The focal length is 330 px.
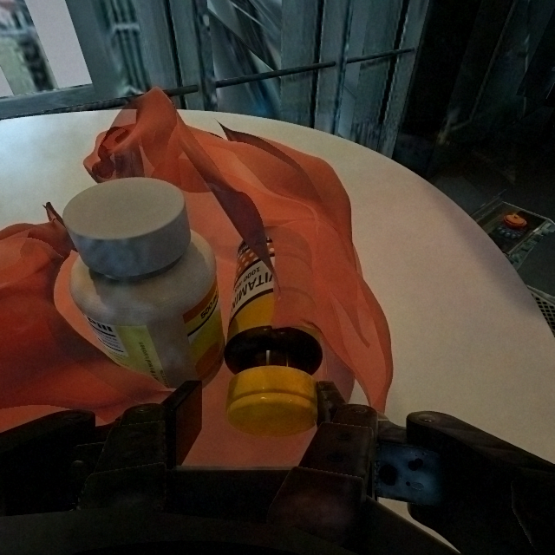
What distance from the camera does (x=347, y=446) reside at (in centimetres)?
6.5

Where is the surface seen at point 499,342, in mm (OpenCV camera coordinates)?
(142, 42, 208)

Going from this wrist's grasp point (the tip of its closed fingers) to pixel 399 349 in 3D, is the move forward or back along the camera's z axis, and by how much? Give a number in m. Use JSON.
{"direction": "forward", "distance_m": 0.061}

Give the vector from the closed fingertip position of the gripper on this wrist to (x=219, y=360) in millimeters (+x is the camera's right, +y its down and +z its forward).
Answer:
(-22, -12, 25)

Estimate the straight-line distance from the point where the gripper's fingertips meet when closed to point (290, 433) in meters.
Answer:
0.02

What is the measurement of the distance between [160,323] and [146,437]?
55 millimetres

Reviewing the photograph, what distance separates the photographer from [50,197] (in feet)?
1.19

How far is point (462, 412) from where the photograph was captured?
17.4 cm

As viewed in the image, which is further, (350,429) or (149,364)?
(149,364)

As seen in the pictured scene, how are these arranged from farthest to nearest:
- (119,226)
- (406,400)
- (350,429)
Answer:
1. (406,400)
2. (119,226)
3. (350,429)

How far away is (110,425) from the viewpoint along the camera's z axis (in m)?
0.10

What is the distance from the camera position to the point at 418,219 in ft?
1.06

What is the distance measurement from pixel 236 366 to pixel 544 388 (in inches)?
6.84

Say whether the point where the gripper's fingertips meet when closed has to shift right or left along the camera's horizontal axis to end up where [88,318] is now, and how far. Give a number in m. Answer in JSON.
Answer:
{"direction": "left", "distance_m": 0.062}

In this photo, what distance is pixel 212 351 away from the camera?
15.4 centimetres

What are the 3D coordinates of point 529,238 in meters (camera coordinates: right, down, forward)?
(1.222, -0.187, 1.582)

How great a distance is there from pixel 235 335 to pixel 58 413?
72 mm

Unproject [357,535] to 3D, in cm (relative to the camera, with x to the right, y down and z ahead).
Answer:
(1.0, 3.4, 4.2)

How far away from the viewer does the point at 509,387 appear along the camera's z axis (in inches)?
7.28

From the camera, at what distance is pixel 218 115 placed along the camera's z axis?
1.981ft

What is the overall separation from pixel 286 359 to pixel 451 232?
0.788 ft

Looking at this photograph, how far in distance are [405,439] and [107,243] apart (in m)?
0.10

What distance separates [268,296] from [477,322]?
15.6 cm

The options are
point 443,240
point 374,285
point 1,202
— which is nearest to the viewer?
point 374,285

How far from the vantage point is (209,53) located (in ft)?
4.45

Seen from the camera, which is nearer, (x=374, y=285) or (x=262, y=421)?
(x=262, y=421)

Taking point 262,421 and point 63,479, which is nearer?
point 63,479
